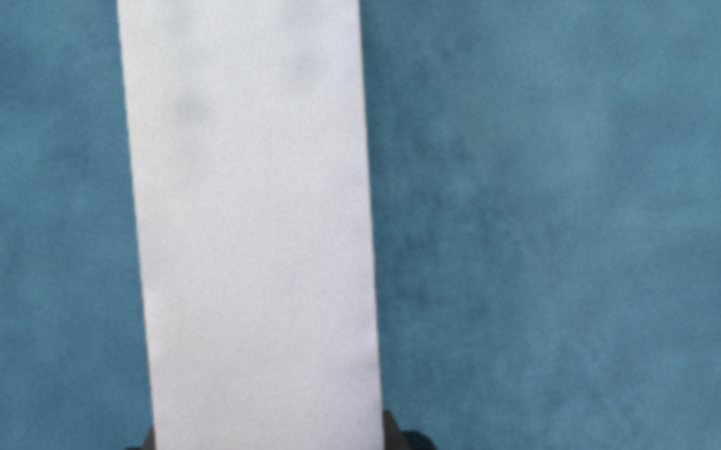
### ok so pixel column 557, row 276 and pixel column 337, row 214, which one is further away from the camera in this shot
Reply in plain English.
Pixel column 557, row 276.

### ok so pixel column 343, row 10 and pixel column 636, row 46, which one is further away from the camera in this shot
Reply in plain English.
Pixel column 636, row 46.

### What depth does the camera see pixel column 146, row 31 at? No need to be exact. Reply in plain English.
I'd estimate 0.12 meters.

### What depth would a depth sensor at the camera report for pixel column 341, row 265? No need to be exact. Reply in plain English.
It's roughly 0.12 meters from the lens.

